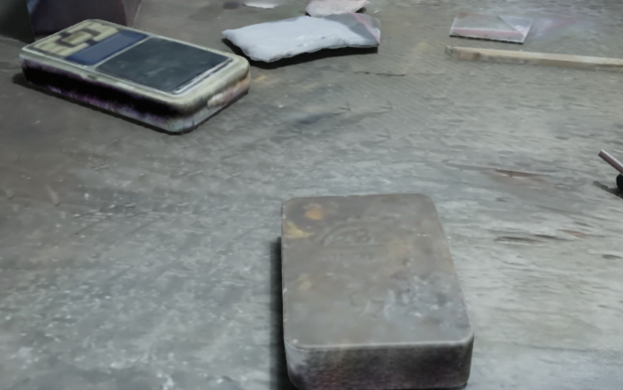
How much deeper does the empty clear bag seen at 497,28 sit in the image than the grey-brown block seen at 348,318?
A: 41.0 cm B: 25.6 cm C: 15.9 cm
B: 25.6 cm
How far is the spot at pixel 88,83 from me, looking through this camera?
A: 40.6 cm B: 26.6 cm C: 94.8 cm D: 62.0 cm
A: 40.6 cm
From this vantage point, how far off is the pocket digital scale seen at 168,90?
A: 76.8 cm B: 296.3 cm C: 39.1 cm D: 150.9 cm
C: 39.1 cm
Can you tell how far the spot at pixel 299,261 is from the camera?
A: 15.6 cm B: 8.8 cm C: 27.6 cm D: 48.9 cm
C: 27.6 cm
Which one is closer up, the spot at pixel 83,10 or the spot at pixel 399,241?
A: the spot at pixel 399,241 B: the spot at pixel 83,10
A: the spot at pixel 399,241
